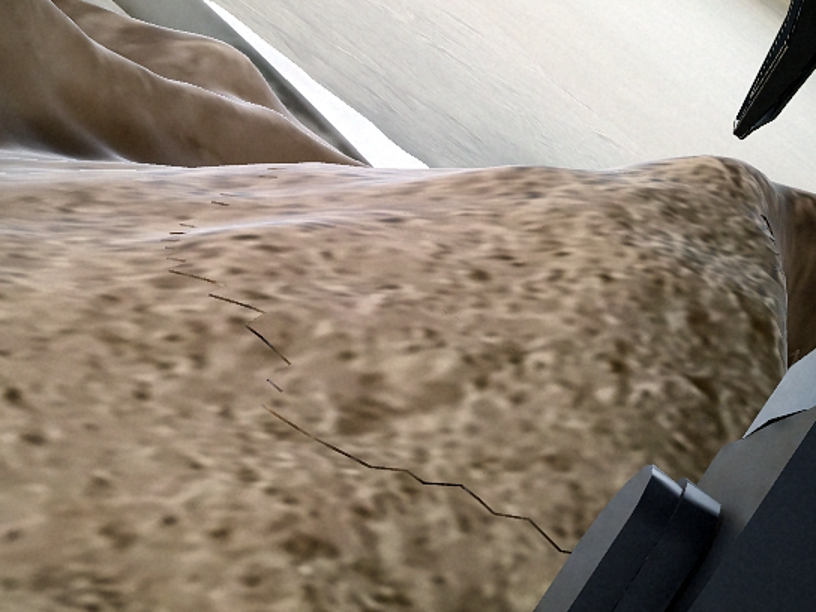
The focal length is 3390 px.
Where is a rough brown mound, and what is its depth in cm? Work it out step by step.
Pixel: (353, 368)
Endpoints: (283, 323), (502, 441)
Size in pixels = √((502 − 283)² + (441 − 323)²) = 249 px
Actual size ≈ 7.4 cm
Depth = focal length × actual size / size in pixels = 3390 × 7.4 / 249 = 100.7 cm
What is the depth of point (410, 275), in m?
1.02
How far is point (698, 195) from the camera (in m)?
1.08
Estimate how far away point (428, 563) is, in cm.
92.4
